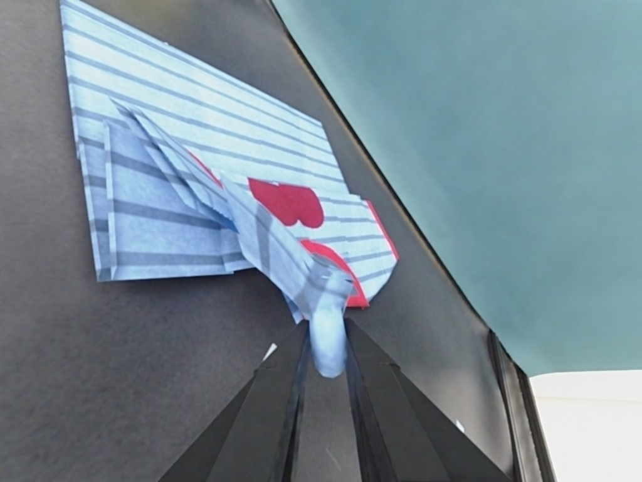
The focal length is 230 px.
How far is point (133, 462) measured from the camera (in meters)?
0.108

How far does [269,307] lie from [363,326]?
0.400ft

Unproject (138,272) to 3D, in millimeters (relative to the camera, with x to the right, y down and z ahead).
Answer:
(-90, 15, 114)

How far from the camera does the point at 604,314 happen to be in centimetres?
45.5

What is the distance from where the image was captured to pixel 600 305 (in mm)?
451

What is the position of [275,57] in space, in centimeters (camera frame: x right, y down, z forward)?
(-7.3, -29.4, 37.2)

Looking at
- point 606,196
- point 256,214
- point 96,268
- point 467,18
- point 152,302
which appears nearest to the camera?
point 256,214

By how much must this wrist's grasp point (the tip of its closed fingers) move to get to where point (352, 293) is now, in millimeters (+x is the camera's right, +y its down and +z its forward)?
(32, 18, 156)

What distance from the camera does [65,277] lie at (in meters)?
0.116

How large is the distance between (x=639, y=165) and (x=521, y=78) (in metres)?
0.214

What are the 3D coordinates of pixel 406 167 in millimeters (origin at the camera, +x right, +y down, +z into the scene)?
(172, -147, 466)

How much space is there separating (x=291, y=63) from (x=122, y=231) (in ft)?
1.403

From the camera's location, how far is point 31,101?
0.442 ft

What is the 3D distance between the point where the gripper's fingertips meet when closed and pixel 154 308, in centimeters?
10.8

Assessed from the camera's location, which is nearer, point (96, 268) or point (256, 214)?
point (256, 214)

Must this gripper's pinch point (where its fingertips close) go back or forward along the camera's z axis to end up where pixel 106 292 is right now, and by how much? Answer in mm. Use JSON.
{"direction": "forward", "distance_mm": 29}

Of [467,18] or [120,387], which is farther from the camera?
[467,18]

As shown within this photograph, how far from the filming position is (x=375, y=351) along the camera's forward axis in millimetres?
70

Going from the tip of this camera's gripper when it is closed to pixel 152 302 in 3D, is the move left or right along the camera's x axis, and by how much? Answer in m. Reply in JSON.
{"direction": "left", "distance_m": 0.101}

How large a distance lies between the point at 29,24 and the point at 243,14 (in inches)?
11.72

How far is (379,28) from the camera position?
39.0 cm

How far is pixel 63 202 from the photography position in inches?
5.00

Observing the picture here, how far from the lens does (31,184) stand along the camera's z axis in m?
0.121

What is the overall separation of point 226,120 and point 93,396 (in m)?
0.229

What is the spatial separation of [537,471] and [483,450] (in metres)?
0.263

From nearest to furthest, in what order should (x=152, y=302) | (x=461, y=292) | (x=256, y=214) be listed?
(x=256, y=214)
(x=152, y=302)
(x=461, y=292)
